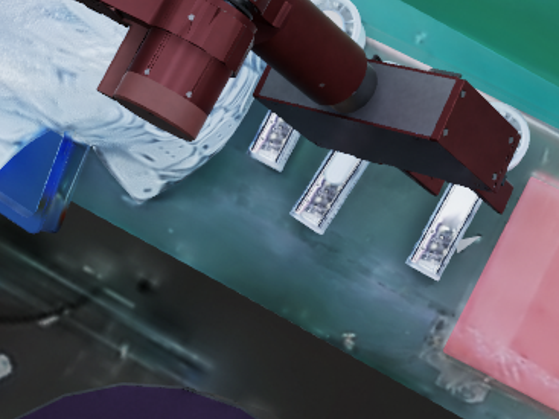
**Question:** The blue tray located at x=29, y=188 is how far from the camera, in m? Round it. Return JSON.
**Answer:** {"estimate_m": 1.27}

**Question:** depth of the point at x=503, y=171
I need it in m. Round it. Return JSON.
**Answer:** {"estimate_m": 0.95}

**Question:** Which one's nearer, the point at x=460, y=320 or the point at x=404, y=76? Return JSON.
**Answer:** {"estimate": "point at x=404, y=76"}

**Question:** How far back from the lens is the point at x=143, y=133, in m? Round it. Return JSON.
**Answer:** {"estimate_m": 1.20}

